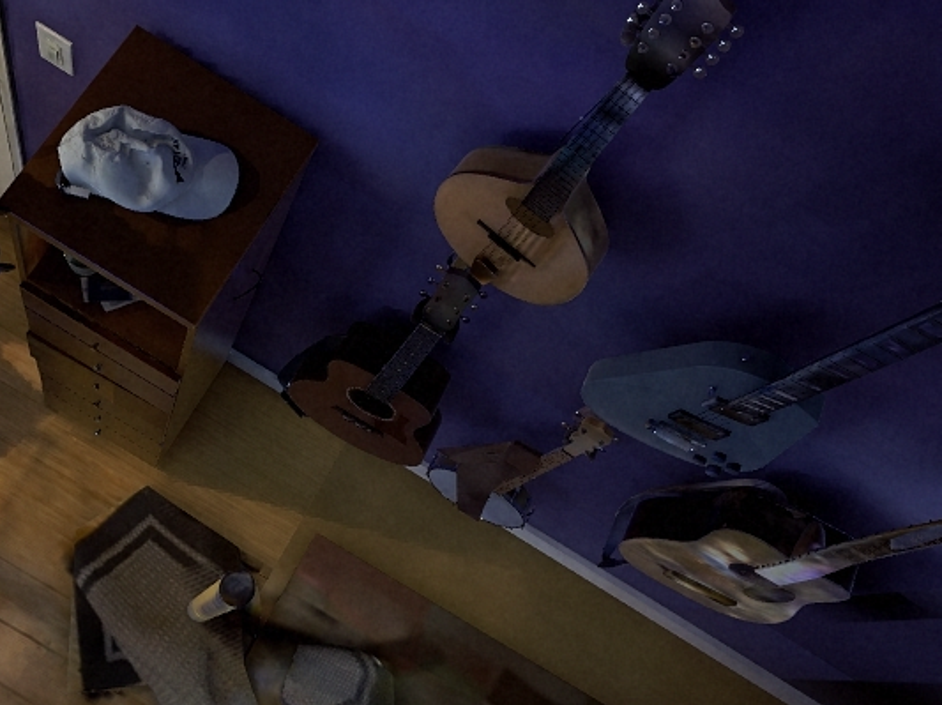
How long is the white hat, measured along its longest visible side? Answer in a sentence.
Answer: I'd say 0.29 m.
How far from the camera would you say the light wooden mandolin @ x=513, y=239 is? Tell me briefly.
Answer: Maybe 1.61 m.
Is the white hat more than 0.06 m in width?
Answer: yes
